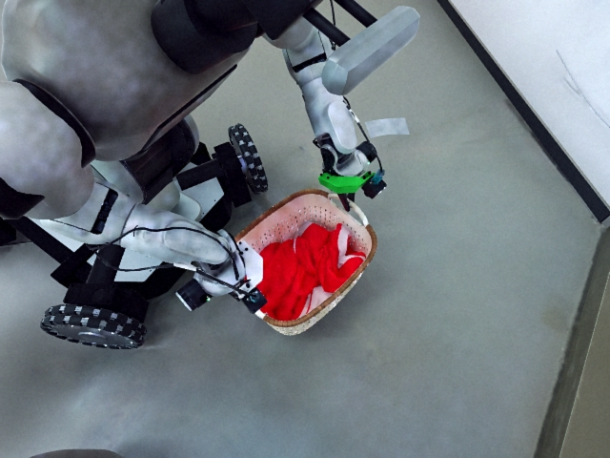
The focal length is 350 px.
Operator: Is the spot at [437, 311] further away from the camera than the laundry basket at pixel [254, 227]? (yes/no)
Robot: Yes
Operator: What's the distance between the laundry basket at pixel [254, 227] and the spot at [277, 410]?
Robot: 39.9 cm
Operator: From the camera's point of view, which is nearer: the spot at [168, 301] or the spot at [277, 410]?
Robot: The spot at [277, 410]
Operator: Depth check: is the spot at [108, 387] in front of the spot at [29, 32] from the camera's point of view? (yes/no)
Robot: No
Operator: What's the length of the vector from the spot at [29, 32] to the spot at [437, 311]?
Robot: 87.1 cm
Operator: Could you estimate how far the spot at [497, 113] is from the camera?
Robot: 123.0 cm
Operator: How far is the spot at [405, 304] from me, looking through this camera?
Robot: 87.3 cm
